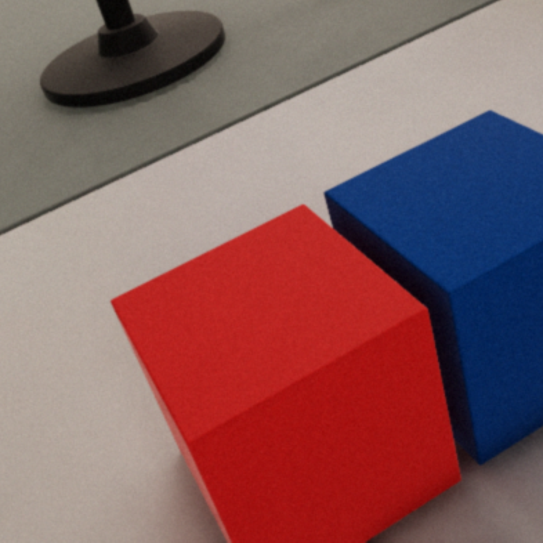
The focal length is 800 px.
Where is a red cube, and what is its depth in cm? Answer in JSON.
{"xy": [328, 451], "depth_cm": 14.7}
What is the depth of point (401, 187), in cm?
17.9
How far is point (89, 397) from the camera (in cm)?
22.1
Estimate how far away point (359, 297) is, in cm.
15.1
